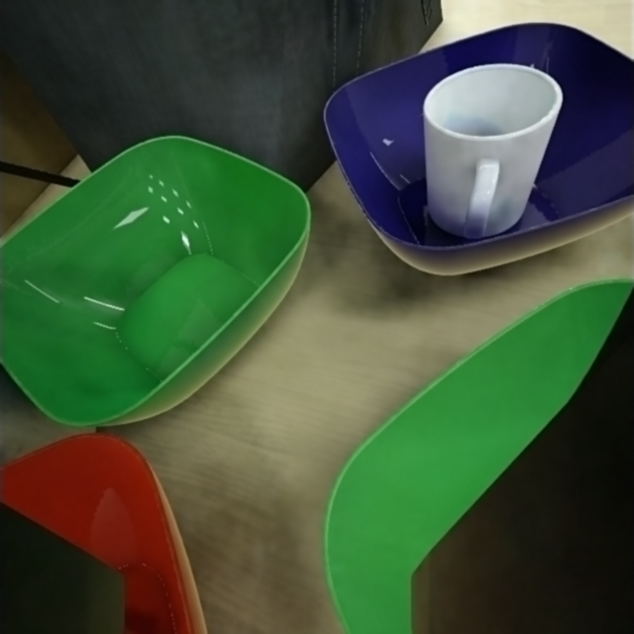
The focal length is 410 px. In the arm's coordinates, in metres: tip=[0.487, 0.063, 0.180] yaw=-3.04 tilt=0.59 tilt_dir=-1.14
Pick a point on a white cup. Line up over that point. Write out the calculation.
White cup: pixel (478, 168)
Where the gripper would land: (359, 588)
Error right in the image ≈ 0.092 m
Error up in the image ≈ 0.206 m
Image right, in the arm's axes = (cos(yaw), sin(yaw)) = (cos(-3.04), sin(-3.04)) = (-0.995, -0.101)
Image up, in the arm's axes = (-sin(yaw), cos(yaw)) = (0.101, -0.995)
Move = error right * image right + error up * image up = 0.092 * (-0.995, -0.101) + 0.206 * (0.101, -0.995) = (-0.071, -0.214) m
Goal = tip + move = (0.487, 0.063) + (-0.071, -0.214) = (0.416, -0.151) m
Distance to move = sqrt((-0.071)^2 + (-0.214)^2) = 0.225 m
Already lined up (within 0.02 m)? 0.225 >= 0.02, so no
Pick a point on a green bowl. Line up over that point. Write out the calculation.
Green bowl: pixel (197, 266)
Where the gripper would land: (359, 588)
Error right in the image ≈ -0.126 m
Error up in the image ≈ 0.231 m
Image right, in the arm's axes = (cos(yaw), sin(yaw)) = (cos(-3.04), sin(-3.04)) = (-0.995, -0.101)
Image up, in the arm's axes = (-sin(yaw), cos(yaw)) = (0.101, -0.995)
Move = error right * image right + error up * image up = -0.126 * (-0.995, -0.101) + 0.231 * (0.101, -0.995) = (0.149, -0.217) m
Goal = tip + move = (0.487, 0.063) + (0.149, -0.217) = (0.636, -0.154) m
Distance to move = sqrt(0.149^2 + (-0.217)^2) = 0.263 m
Already lined up (within 0.02 m)? 0.263 >= 0.02, so no
